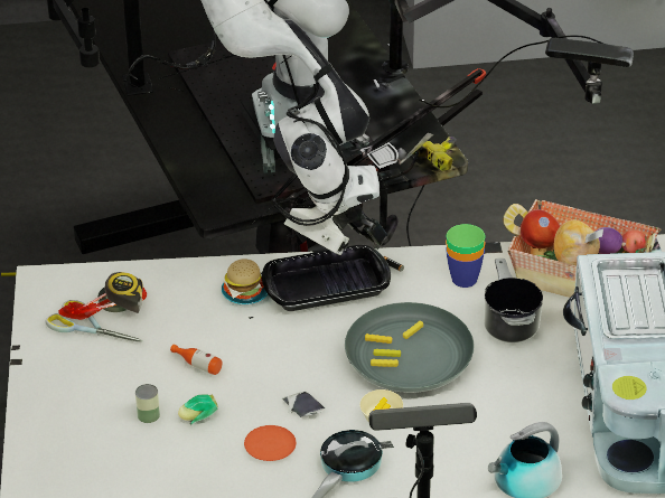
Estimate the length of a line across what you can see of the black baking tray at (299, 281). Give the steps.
Actual span ≈ 26.0 cm
Edge pixels: (264, 288), (389, 266)
Span in pixels = sqrt((389 - 264)^2 + (288 - 266)^2) = 127 px
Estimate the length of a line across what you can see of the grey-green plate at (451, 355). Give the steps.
Actual span ≈ 24.9 cm
Edge pixels: (344, 347), (473, 347)
Span in pixels = 473 - 344 = 129 px
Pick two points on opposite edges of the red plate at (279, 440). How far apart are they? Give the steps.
Actual span ≈ 9.8 cm
Edge pixels: (244, 443), (296, 443)
Span in pixels = 296 - 244 = 52 px
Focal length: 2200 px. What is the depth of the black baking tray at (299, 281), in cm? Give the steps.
Distance from the camera = focal length * actual span / span in pixels = 2200 * 26.0 / 127 = 450.4 cm
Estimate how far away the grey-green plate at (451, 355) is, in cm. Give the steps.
Distance from the camera = focal length * actual span / span in pixels = 2200 * 24.9 / 129 = 424.7 cm
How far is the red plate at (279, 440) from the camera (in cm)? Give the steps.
Distance from the camera = focal length * actual span / span in pixels = 2200 * 9.8 / 52 = 414.6 cm
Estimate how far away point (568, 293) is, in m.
4.405
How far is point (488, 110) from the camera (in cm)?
624.2
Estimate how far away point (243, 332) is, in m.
4.340
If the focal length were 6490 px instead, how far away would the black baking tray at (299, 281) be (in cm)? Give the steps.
Distance from the camera = focal length * actual span / span in pixels = 6490 * 26.0 / 127 = 1328.7 cm
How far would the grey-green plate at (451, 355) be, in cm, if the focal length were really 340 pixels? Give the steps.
Distance from the camera = focal length * actual span / span in pixels = 340 * 24.9 / 129 = 65.6 cm
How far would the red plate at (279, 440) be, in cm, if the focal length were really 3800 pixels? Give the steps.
Distance from the camera = focal length * actual span / span in pixels = 3800 * 9.8 / 52 = 716.2 cm
